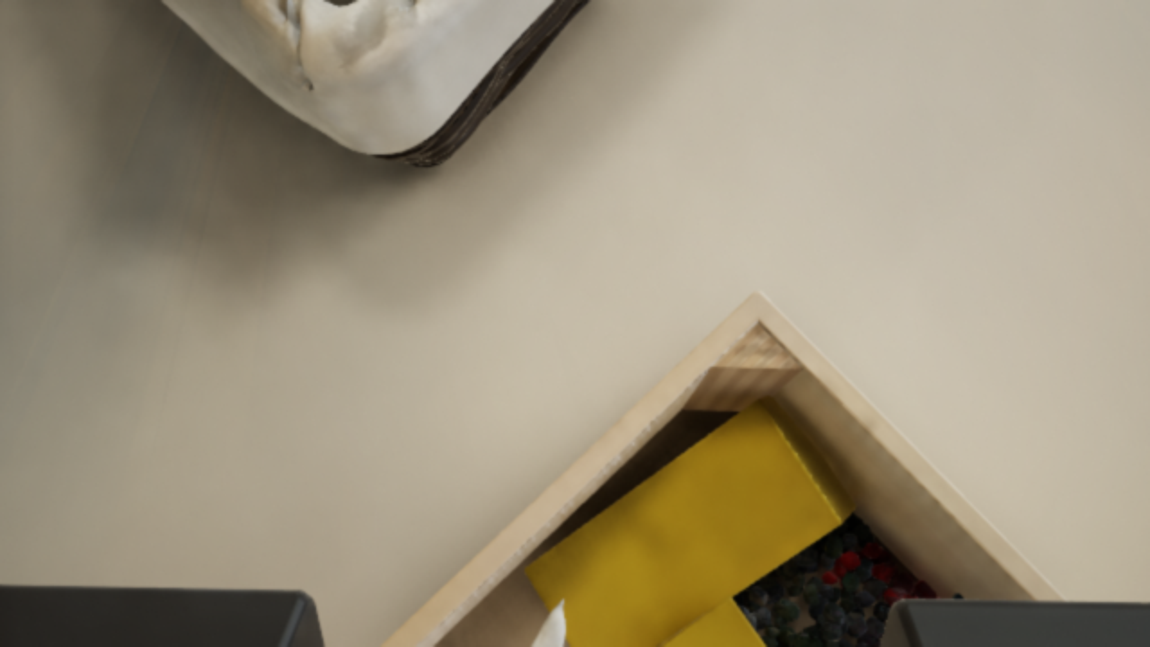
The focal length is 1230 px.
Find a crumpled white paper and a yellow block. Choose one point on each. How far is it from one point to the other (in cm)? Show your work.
Crumpled white paper: pixel (552, 628), depth ≈ 15.3 cm
Yellow block: pixel (741, 520), depth ≈ 25.0 cm
Difference across the image ≈ 3.7 cm
Depth difference = 25.0 - 15.3 = 9.7 cm
Distance = √(difference across the image² + depth difference²) = √(3.7² + 9.7²) = 10.4 cm
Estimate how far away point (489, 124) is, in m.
0.299
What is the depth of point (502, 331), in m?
0.287
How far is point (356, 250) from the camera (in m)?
0.291
